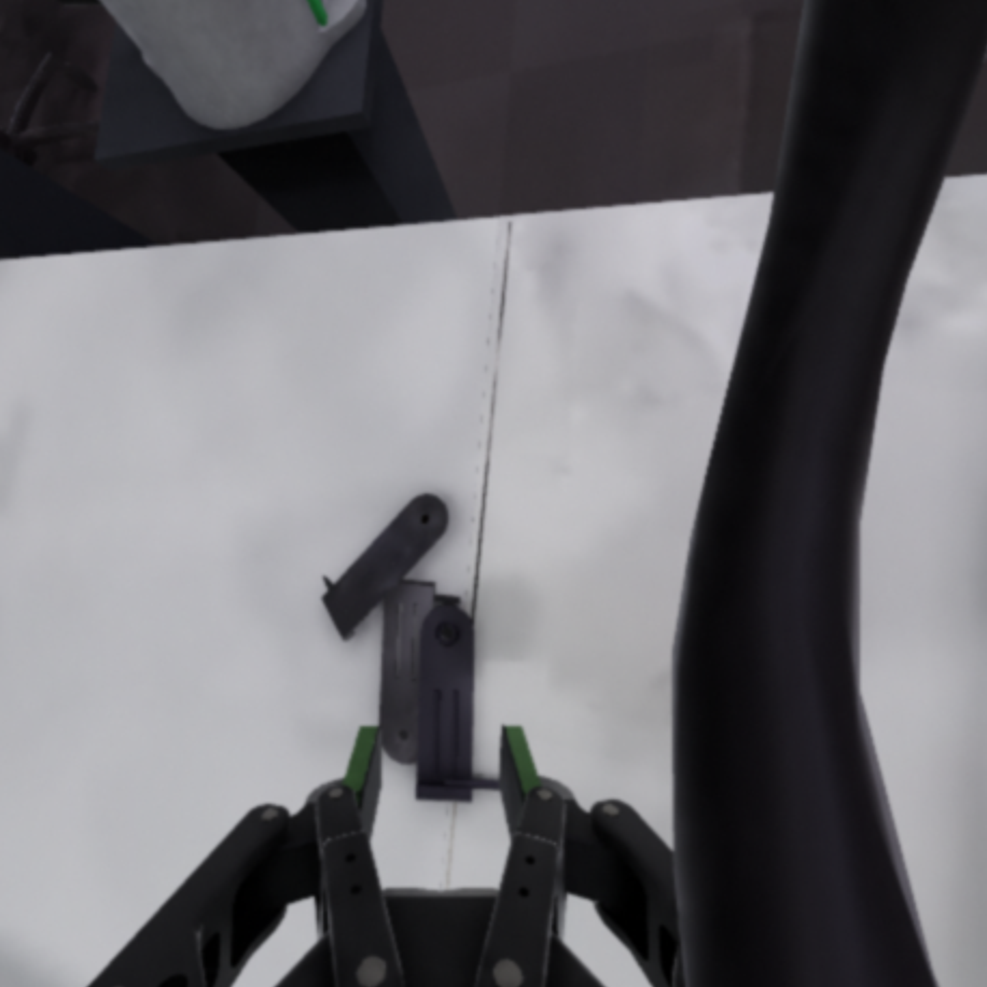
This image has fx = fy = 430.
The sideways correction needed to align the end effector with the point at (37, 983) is 0.283 m left.
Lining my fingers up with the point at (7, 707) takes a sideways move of 0.340 m left.
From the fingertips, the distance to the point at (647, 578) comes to 0.128 m.
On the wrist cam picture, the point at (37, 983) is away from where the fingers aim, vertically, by 0.237 m down.
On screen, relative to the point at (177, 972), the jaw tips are higher.
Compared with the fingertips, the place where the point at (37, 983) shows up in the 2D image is lower.
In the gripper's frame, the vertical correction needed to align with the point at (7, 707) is 0.062 m down.
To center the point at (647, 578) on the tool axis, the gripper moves 0.106 m right and 0.063 m up.
